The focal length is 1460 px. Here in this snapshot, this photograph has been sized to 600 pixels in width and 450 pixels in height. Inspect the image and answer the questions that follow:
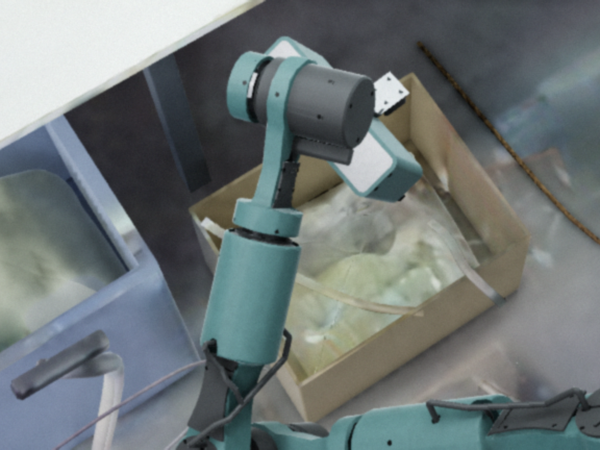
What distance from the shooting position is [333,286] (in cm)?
217.8

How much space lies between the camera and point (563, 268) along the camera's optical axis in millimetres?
2292

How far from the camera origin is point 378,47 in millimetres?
2455

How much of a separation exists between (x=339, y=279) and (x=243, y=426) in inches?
42.32

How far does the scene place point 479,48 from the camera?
2442 mm

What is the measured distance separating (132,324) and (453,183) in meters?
0.59

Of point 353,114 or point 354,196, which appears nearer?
point 353,114

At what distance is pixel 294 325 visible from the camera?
7.277 ft

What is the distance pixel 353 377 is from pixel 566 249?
0.42 meters

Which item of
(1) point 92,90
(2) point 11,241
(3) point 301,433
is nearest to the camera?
(3) point 301,433

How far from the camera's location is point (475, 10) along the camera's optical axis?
2.47 meters

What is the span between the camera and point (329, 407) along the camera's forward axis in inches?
86.77

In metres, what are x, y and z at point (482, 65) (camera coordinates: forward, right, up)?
(2.431, 0.304, 0.266)

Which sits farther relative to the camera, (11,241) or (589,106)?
(589,106)

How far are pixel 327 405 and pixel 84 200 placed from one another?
1.726ft

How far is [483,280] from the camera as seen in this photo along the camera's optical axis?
2041 millimetres

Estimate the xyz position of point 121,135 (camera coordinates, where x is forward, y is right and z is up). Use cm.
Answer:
(242.5, -29.6, 14.7)
